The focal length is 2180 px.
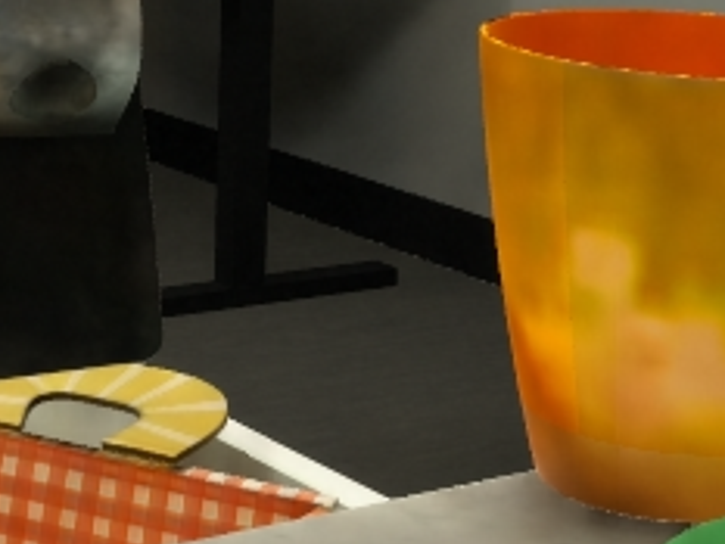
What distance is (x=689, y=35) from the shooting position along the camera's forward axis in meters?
0.424

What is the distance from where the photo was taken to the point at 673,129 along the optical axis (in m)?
0.352

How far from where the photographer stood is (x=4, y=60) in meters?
0.199

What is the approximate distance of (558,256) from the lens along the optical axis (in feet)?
1.217

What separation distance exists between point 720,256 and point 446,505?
69 millimetres

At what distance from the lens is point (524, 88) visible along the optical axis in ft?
1.205

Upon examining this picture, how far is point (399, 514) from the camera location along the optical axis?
0.383 metres

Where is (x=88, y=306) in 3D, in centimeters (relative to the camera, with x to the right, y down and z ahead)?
(-2.7, 0.3, 21.3)

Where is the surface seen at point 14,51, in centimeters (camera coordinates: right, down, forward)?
(-3.1, -2.0, 19.9)

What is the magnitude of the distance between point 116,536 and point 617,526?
239mm

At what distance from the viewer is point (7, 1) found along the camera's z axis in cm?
19.8

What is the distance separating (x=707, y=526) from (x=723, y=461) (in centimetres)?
11.9

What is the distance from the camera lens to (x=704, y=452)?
374 mm

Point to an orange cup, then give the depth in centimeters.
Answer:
(658, 250), 36.0 centimeters
